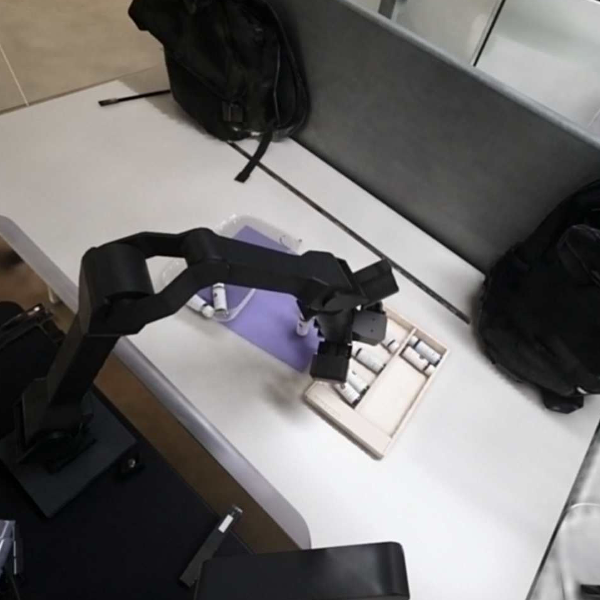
1. what depth is the black bag at (198, 44) at
A. 62.9 cm
B. 164.7 cm
C. 38.8 cm
D. 101.8 cm
D. 101.8 cm
2. Determine whether the black backpack at (590, 299) is positioned farther from the camera than the point at (496, 386).
A. No
B. Yes
A. No
3. Estimate the camera's range to the point at (143, 448).
A. 39.0 cm
B. 67.9 cm
C. 22.4 cm
B. 67.9 cm
4. The point at (1, 263) is how far from the camera?
A. 174.7 cm
B. 100.7 cm
C. 303.2 cm
A. 174.7 cm
5. If I'm looking through this camera, how far away is the point at (379, 85)?
A. 95.0 cm
B. 158.7 cm
A. 95.0 cm
6. Let me know the depth of the point at (356, 143).
A. 157.1 cm
B. 225.0 cm
C. 109.7 cm
D. 76.6 cm
C. 109.7 cm
7. is the camera less than 240 cm away from the point at (283, 142)
A. Yes
B. No
A. Yes
